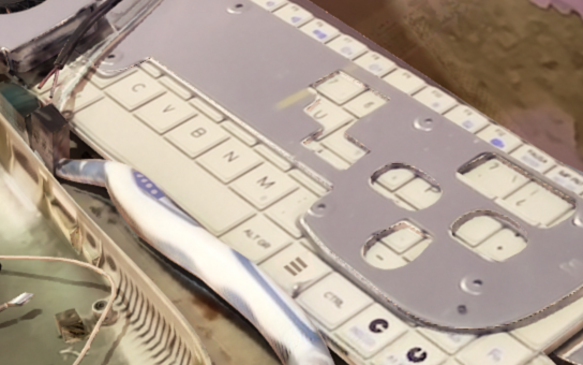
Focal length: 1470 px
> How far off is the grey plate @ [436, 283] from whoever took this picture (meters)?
0.387 metres.
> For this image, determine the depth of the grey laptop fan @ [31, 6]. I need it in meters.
0.500 metres.
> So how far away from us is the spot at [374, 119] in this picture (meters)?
0.445 metres.
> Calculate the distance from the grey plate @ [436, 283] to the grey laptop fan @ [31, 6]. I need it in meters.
0.190 metres.
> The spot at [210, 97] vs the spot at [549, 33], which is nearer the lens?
The spot at [210, 97].
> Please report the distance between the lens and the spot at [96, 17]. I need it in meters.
0.485 metres.
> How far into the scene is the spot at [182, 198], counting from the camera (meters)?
0.430 metres.
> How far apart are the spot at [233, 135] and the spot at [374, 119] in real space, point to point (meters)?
0.044 metres.
